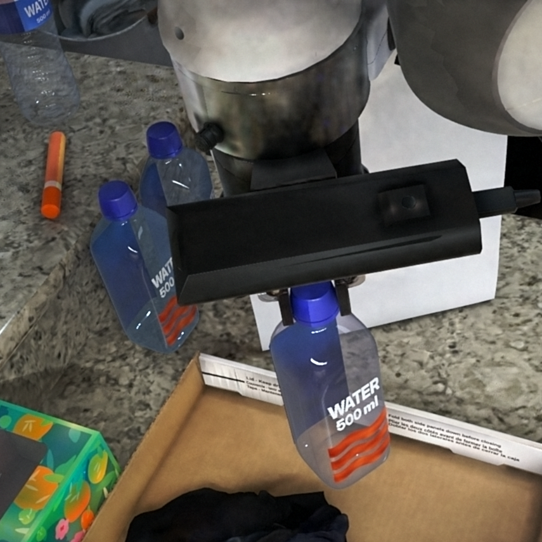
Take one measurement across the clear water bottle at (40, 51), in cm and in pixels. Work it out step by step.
Physical span ≈ 5.7 cm
Edge pixels: (6, 66), (60, 44)
Span in the image = √((60 - 6)² + (66 - 44)²) = 58 px
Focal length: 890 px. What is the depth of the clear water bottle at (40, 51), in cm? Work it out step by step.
Distance from the camera = focal length · physical span / span in the image = 890 · 5.7 / 58 = 87.5 cm
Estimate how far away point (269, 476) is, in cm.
74.6
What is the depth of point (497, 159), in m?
0.731
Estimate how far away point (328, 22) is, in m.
0.354
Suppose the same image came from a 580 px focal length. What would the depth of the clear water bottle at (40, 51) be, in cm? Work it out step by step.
Distance from the camera = focal length · physical span / span in the image = 580 · 5.7 / 58 = 57.0 cm
